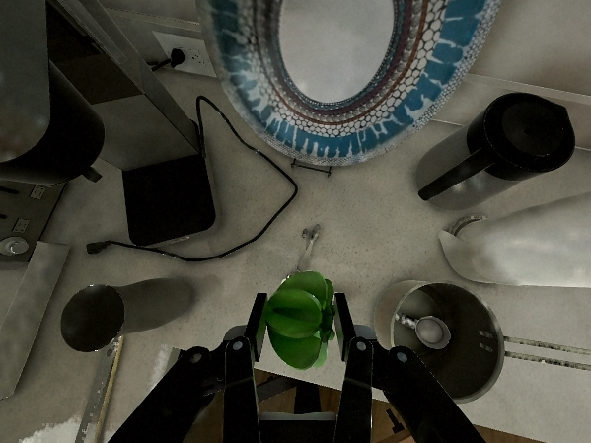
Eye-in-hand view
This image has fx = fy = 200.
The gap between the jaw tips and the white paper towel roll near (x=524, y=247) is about 13.9 inches.
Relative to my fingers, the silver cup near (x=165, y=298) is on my left.
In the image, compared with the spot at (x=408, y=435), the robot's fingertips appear higher.
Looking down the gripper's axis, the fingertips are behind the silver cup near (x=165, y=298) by 5.6 inches.
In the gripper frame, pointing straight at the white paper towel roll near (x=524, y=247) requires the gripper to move down.
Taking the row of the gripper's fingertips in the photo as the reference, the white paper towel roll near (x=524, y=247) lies above it.
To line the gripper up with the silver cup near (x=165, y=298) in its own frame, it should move 9.0 inches left and 4.9 inches down.
